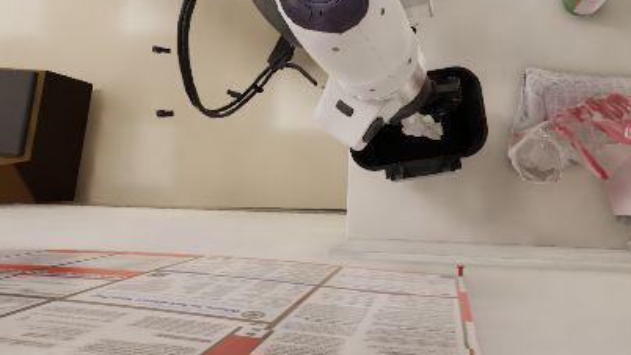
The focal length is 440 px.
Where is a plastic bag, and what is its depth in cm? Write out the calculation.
Position in the image: (601, 151)
Opposite edges: (584, 101), (617, 167)
Size in pixels = √((617 - 584)² + (167 - 101)²) = 74 px
Actual size ≈ 10.4 cm
Depth = focal length × actual size / size in pixels = 440 × 10.4 / 74 = 61.8 cm
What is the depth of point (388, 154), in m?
0.765
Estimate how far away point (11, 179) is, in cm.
150.1
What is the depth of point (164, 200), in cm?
175.6
